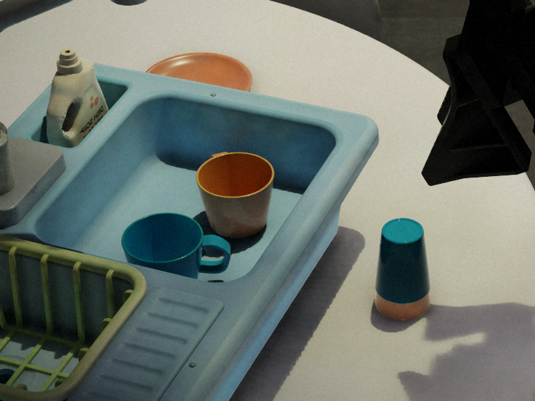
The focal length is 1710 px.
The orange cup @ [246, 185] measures 0.05 meters across.
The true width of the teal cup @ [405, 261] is 0.04 meters.
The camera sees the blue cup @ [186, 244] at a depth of 1.24 meters.
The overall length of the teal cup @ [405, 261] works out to 0.06 meters.
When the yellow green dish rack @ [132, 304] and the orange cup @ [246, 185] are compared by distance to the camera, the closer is the yellow green dish rack.
